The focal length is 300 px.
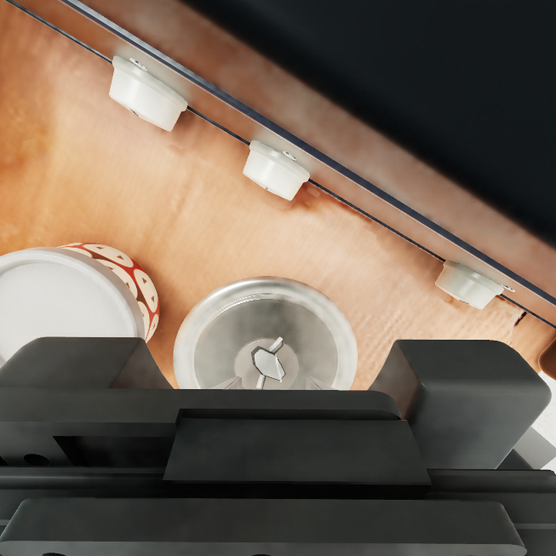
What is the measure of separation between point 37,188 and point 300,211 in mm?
120

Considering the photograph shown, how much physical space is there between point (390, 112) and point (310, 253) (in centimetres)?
11.1

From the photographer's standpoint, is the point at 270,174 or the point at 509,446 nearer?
the point at 509,446

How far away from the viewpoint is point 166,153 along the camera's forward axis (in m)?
0.138

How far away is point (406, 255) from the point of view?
0.510ft

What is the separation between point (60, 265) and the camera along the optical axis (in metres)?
0.117

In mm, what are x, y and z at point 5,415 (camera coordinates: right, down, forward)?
(-33, 17, 36)

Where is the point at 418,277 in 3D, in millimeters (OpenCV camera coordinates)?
(73, 0, 159)

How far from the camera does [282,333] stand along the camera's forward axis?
160 mm

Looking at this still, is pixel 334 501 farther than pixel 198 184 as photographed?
No

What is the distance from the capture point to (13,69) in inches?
5.04

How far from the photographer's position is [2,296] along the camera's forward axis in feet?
0.392

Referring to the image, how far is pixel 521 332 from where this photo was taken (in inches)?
6.68

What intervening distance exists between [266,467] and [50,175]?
0.161 metres

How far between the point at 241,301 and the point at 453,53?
130mm

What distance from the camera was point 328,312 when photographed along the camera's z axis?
158 millimetres

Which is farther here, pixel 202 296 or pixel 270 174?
pixel 202 296
